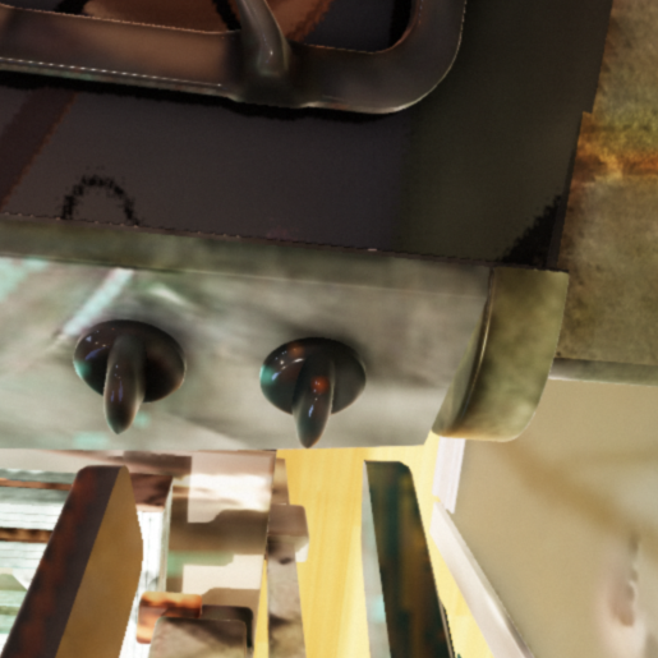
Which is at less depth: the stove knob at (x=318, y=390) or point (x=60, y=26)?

Point (x=60, y=26)

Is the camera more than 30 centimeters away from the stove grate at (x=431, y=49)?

No

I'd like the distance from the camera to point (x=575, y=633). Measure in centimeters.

Approx. 78.1 centimeters

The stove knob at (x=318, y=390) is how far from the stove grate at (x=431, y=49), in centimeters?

Approx. 12.8 centimeters

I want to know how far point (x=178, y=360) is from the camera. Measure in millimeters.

Approx. 251 millimeters

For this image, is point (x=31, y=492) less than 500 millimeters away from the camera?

Yes

